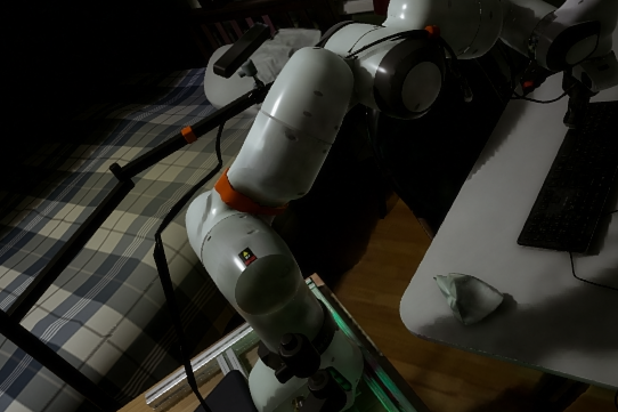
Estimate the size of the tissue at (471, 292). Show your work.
Real span ≈ 9.0 cm
Edges: (460, 274), (485, 316)
Span in the image = √((485 − 460)² + (316 − 274)²) = 49 px
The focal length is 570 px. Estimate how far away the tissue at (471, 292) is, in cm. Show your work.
Distance = focal length × real span ÷ span in the image = 570 × 9.0 ÷ 49 = 104.7 cm
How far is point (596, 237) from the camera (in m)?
1.09
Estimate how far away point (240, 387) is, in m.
1.04
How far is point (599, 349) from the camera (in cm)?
93.5
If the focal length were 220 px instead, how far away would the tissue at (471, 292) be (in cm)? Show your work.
Distance = focal length × real span ÷ span in the image = 220 × 9.0 ÷ 49 = 40.4 cm
